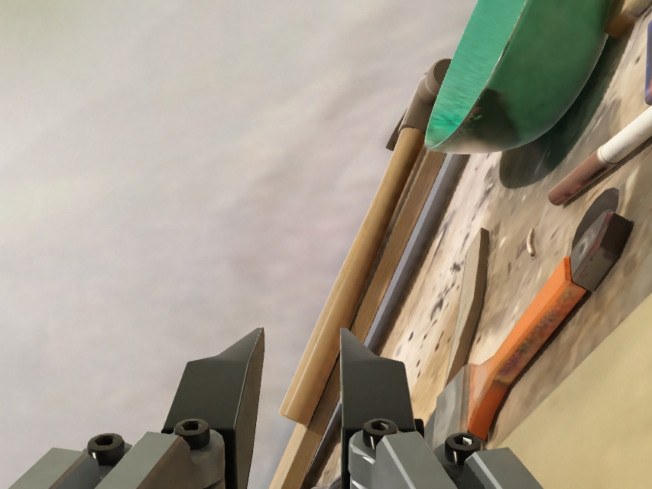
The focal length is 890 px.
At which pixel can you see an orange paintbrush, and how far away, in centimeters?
[480,401], 42.2 centimeters

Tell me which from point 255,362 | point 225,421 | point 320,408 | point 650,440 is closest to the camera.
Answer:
point 225,421

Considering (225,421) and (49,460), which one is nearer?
(49,460)

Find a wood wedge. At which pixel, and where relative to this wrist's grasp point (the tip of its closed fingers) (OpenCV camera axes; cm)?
(469, 311), offset (9.1, 1.8, 31.9)

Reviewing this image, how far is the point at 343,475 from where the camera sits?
15.1cm

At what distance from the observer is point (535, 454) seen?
293mm

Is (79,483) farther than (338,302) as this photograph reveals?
No

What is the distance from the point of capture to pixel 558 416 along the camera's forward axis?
0.29m

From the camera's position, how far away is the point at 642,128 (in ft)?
1.28

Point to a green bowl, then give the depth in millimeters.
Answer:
(494, 87), 488 millimeters

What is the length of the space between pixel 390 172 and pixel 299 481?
0.26 m

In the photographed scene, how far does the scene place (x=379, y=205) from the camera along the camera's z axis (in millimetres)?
721

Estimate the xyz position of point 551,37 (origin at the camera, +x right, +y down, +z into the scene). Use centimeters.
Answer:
(12.3, -11.3, 48.5)

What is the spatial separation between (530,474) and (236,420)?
0.05 metres

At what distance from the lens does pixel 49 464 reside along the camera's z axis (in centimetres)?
12.3

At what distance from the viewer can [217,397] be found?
6.24 inches

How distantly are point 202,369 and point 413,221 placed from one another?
55.2cm

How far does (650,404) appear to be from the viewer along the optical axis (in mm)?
239

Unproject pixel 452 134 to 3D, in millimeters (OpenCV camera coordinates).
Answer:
(74, -65, 523)

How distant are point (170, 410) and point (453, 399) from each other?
0.31 metres
